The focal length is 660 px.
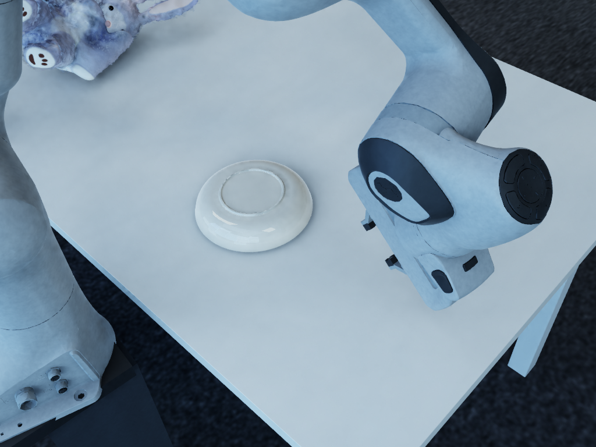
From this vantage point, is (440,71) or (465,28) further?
(465,28)

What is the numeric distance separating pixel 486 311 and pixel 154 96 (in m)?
0.708

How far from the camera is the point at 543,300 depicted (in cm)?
88.3

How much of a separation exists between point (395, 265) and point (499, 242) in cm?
22.6

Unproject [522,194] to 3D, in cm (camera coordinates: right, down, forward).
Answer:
(20.0, -2.6, 58.9)

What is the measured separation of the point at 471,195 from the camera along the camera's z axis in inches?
23.59

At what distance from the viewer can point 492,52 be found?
8.385ft

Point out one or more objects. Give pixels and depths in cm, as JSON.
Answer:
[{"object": "white plate", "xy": [237, 196], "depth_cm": 98.8}]

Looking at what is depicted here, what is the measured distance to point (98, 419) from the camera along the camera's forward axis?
3.023 feet

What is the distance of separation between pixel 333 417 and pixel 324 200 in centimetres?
35.7

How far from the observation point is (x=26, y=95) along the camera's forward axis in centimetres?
123.5

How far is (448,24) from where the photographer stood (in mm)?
630

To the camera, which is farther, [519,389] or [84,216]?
[519,389]

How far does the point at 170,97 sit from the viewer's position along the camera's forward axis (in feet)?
3.981

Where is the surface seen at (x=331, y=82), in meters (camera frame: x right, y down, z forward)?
(0.062, -0.261, 1.224)

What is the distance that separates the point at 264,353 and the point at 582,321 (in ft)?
3.896

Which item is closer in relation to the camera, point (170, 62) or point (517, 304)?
point (517, 304)

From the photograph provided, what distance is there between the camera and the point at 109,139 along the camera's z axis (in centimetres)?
114.0
